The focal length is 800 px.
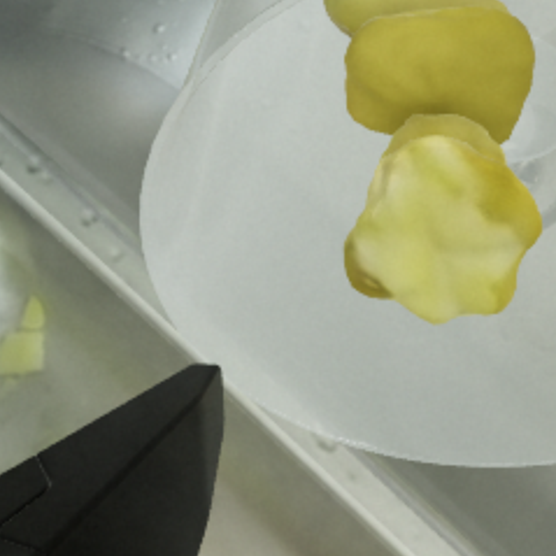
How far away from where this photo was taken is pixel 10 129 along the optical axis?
28.3cm

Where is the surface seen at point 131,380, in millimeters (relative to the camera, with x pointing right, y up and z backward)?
(-74, -51, -417)

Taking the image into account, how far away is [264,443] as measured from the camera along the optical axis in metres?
0.382

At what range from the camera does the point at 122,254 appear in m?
0.275

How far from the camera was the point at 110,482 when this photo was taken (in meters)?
0.075

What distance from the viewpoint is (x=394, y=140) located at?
8.42 inches

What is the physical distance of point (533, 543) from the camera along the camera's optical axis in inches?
14.50

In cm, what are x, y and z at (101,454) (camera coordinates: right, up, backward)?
(-1.7, -1.7, -8.1)

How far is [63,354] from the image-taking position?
427 mm

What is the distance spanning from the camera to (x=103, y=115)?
42.0cm

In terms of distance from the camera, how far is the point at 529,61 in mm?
219
